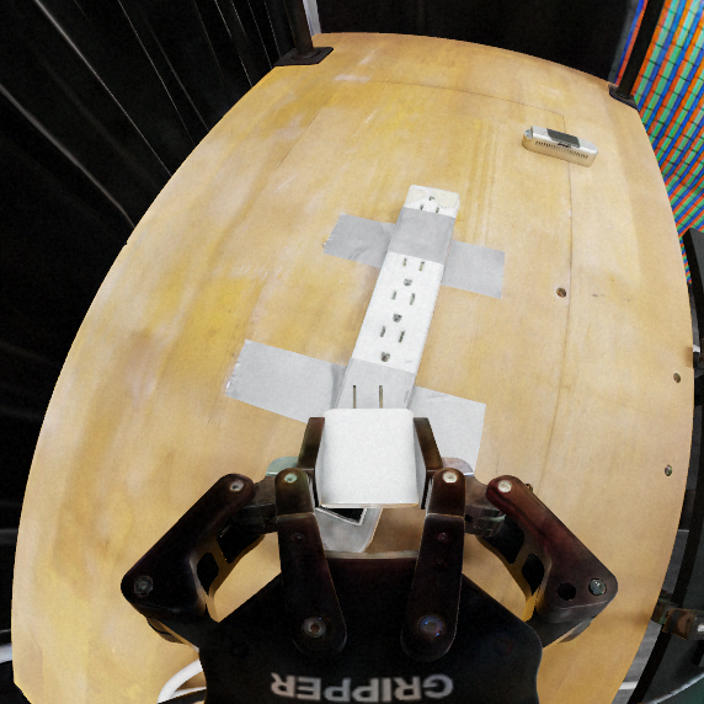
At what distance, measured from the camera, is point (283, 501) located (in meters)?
0.10

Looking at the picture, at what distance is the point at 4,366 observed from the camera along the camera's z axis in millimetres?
245

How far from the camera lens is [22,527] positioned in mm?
237

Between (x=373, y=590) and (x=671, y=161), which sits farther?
(x=671, y=161)

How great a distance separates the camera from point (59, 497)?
24.5cm

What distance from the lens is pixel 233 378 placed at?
0.26 meters

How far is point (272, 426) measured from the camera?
0.24 m

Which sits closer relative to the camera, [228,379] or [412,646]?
[412,646]

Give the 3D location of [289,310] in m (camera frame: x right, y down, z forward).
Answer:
(-0.049, -0.033, 0.276)

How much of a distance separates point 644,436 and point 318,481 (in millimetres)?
249

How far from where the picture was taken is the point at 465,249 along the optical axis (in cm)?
27.6

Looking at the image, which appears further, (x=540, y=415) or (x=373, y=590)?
(x=540, y=415)

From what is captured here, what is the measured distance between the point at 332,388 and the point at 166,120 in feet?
1.42

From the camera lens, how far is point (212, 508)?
0.10m

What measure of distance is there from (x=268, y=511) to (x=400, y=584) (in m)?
0.05

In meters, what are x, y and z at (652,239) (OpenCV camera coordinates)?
(0.307, -0.119, 0.258)

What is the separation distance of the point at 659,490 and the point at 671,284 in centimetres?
19.5

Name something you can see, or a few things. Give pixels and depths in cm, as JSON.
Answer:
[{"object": "white power strip", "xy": [401, 275], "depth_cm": 24.2}, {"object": "duct tape", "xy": [465, 264], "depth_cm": 27.1}, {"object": "white usb charger block", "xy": [360, 452], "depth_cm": 14.3}]
